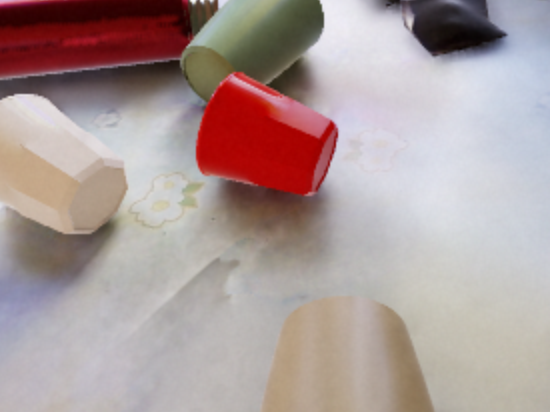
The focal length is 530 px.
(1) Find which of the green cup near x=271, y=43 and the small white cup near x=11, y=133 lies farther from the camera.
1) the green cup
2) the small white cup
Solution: 1) the green cup
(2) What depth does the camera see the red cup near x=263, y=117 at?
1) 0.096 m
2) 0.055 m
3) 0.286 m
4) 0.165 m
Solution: 3) 0.286 m
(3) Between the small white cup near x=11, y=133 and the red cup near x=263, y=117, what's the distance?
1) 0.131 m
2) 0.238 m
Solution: 1) 0.131 m
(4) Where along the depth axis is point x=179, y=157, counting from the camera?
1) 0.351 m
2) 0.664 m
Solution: 1) 0.351 m
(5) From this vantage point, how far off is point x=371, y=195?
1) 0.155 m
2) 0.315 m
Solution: 2) 0.315 m
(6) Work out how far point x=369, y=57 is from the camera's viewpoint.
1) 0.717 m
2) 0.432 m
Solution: 2) 0.432 m
